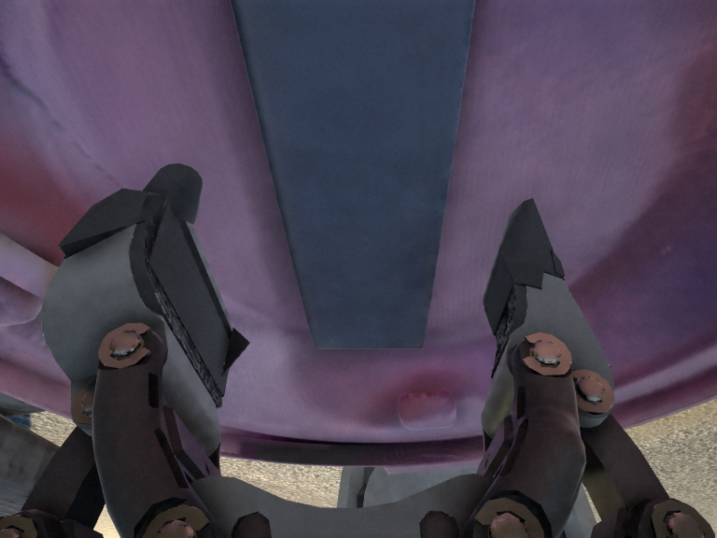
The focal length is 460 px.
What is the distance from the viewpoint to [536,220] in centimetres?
11.5

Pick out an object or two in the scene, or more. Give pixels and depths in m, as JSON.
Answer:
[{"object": "long grey whetstone", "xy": [325, 71], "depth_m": 0.100}]

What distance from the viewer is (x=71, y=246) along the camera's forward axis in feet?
0.266

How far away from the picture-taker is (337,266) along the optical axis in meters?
0.150

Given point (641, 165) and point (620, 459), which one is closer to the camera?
point (620, 459)

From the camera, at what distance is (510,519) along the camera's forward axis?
5.8 cm

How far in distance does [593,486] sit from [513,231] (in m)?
0.057

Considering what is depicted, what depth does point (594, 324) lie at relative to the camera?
18.3cm

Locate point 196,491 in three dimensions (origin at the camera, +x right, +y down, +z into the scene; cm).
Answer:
(-2.4, 3.3, 6.7)

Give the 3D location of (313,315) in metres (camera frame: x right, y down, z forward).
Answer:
(-0.017, 0.017, 0.171)

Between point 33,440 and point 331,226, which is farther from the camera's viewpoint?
point 33,440

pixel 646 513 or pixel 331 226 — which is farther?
pixel 331 226

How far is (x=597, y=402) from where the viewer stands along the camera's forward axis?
0.275 feet

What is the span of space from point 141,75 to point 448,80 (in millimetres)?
79

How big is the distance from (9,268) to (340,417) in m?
0.143

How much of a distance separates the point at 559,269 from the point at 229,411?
0.158 m

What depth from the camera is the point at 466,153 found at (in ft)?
0.452

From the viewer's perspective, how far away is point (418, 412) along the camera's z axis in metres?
0.208
